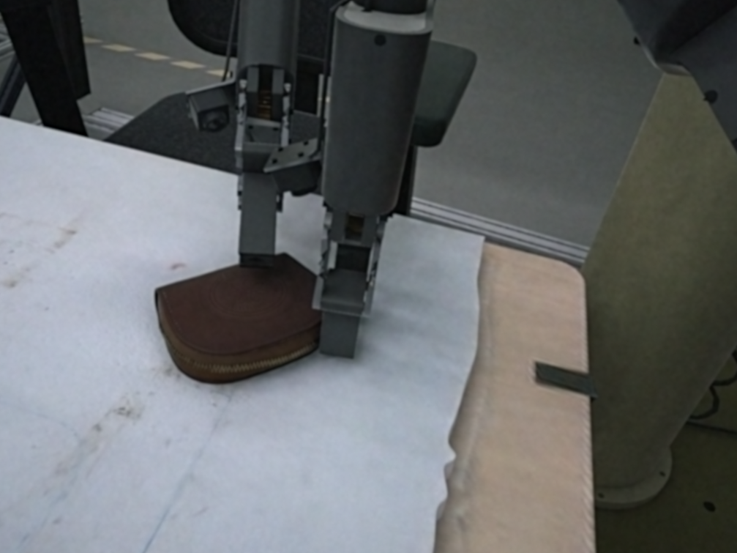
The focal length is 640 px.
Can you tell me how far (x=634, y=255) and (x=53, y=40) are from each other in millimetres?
819

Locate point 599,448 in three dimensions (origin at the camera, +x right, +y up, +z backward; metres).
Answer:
(0.240, -0.178, -0.671)

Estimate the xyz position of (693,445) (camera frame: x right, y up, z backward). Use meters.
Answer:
(0.393, -0.204, -0.786)

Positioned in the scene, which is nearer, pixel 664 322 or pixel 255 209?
pixel 255 209

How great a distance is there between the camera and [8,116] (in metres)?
1.705

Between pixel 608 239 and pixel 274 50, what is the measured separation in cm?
34.7

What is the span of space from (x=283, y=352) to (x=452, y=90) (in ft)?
1.255

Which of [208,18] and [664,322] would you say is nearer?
[664,322]

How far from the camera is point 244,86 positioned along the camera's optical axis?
41.4 centimetres

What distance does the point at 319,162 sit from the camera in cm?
37.1

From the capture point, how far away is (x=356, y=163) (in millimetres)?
309

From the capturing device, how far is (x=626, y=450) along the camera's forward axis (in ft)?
2.178

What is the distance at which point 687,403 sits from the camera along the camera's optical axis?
0.627 metres

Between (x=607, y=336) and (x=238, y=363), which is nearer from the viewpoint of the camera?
(x=238, y=363)

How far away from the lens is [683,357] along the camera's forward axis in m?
0.580

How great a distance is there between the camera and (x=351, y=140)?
11.89 inches

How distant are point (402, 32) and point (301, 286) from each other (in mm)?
203
